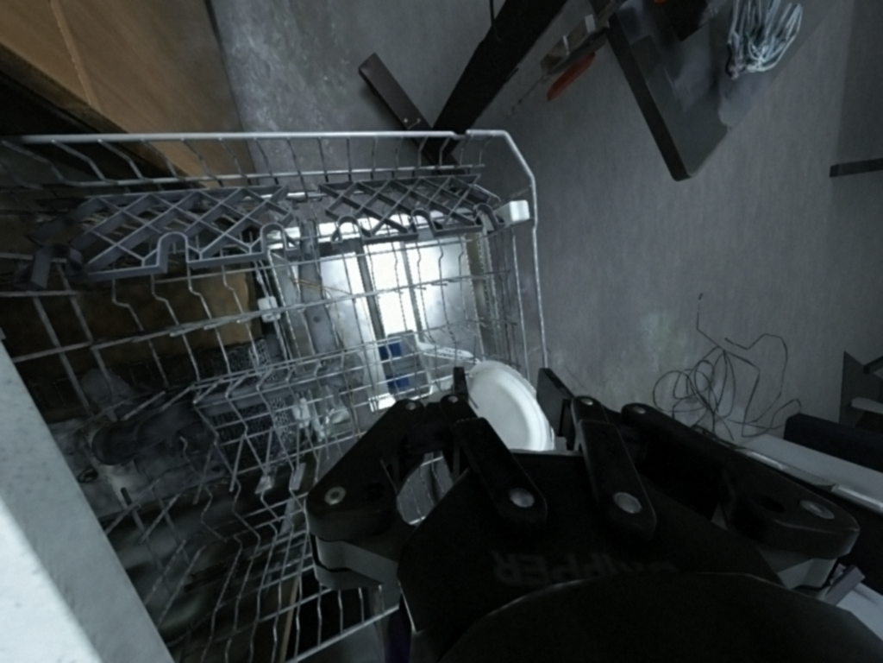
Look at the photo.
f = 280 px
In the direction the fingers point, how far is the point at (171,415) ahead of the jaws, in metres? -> 0.132 metres
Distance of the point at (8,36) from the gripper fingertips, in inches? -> 14.9 inches
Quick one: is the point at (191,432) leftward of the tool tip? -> yep
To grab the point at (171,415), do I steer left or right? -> left
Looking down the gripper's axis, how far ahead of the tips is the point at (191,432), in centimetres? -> 16.0 centimetres
